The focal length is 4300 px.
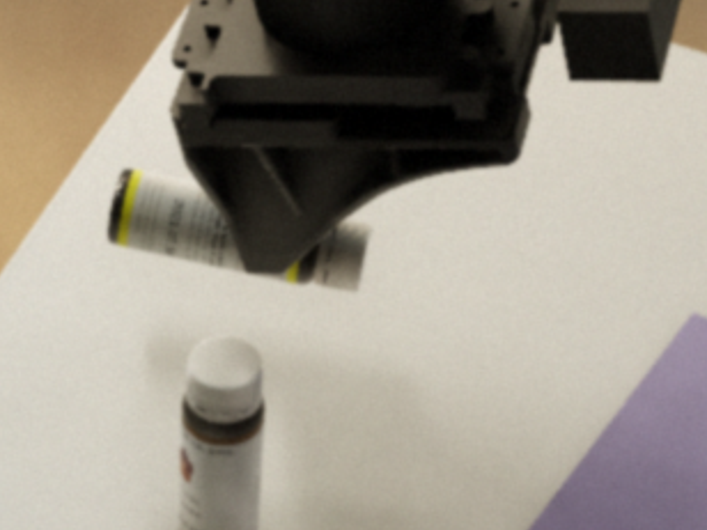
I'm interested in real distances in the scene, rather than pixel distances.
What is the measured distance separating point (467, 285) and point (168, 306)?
94 mm

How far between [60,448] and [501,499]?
0.133 meters

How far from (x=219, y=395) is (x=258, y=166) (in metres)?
0.083

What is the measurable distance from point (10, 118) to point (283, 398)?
1.183m

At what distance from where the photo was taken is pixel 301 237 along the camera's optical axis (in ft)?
4.184

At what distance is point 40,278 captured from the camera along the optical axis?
1.340m

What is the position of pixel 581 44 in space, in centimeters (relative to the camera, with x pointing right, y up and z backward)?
(6.1, 5.9, -115.6)

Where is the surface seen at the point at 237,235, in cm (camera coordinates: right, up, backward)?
(-3.4, 0.9, -127.9)

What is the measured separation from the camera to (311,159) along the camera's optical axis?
4.095 ft

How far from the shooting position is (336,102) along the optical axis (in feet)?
3.949

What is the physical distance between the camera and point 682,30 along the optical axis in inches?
100.49

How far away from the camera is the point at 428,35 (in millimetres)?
1202

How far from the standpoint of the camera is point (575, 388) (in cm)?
131.8

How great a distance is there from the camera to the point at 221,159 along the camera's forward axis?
1257mm
